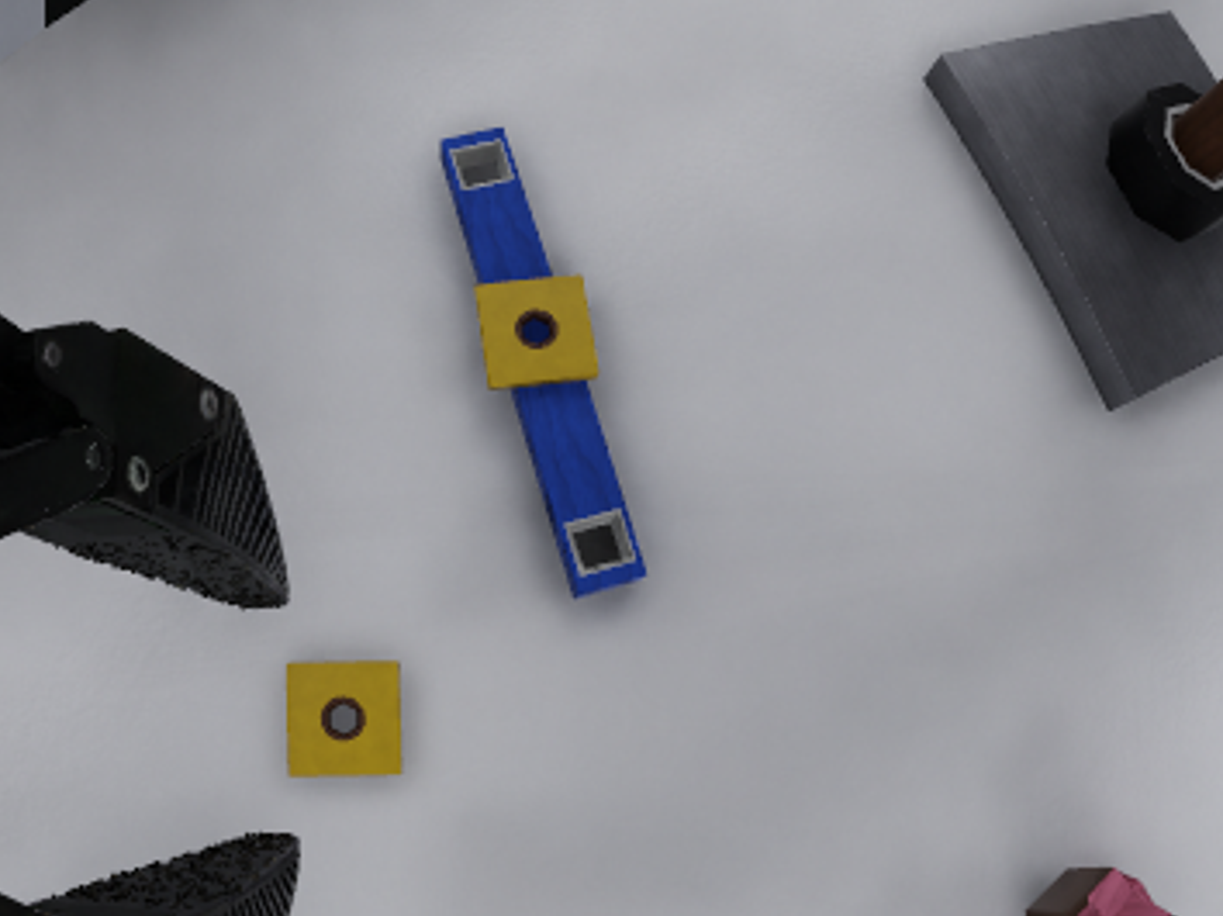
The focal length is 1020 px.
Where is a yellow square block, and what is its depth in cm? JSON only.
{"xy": [319, 755], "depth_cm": 23.9}
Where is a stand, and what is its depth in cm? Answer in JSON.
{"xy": [1127, 264], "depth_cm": 27.5}
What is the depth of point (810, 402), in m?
0.27
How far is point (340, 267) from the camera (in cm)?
26.3
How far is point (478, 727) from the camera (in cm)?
24.8
